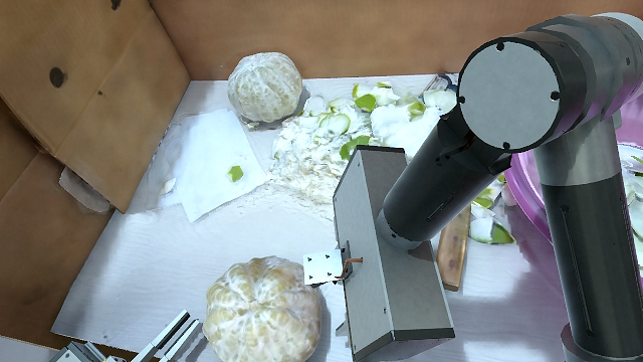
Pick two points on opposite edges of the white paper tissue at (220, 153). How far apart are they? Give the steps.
Actual size ≈ 13.2 cm
Edges: (174, 177), (247, 140)
Size in the image = sqrt((247 - 174)^2 + (177 - 140)^2) = 82 px
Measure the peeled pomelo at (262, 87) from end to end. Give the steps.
Actual size ≈ 12.0 cm
Edges: (227, 87), (302, 87)
Size in the image = 302 - 227 = 75 px
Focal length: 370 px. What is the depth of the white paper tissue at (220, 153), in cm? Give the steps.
Depth = focal length * actual size / size in the image = 370 * 13.2 / 82 = 59.6 cm
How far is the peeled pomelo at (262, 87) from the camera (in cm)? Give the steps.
Depth = focal length * actual size / size in the image = 370 * 12.0 / 75 = 59.2 cm
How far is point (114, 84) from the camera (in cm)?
53.9
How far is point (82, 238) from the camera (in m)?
0.531
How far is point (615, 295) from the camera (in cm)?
18.4
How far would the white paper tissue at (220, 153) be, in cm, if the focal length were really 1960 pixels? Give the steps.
Depth = focal length * actual size / size in the image = 1960 * 13.2 / 82 = 315.5 cm
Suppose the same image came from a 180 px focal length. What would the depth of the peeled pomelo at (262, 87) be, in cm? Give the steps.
Depth = focal length * actual size / size in the image = 180 * 12.0 / 75 = 28.8 cm
